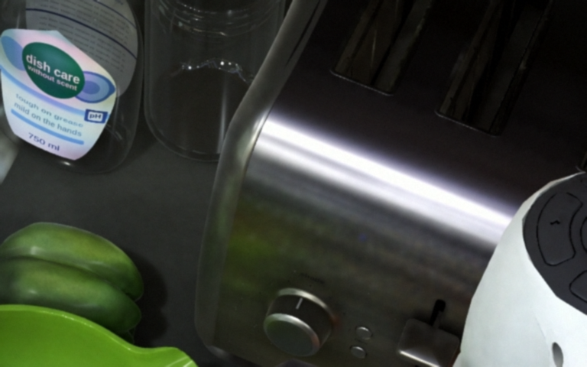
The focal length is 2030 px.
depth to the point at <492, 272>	70.0 cm
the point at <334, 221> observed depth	100.4 cm
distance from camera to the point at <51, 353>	109.1 cm
